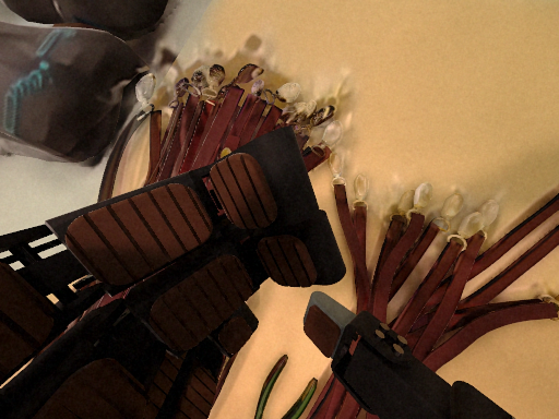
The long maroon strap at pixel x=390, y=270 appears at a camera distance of 0.21 m.
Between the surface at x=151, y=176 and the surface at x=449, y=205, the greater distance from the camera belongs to the surface at x=151, y=176.
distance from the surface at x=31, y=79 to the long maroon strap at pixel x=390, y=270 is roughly 0.59 m
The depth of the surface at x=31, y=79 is 0.25 m.
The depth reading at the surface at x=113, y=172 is 0.26 m.
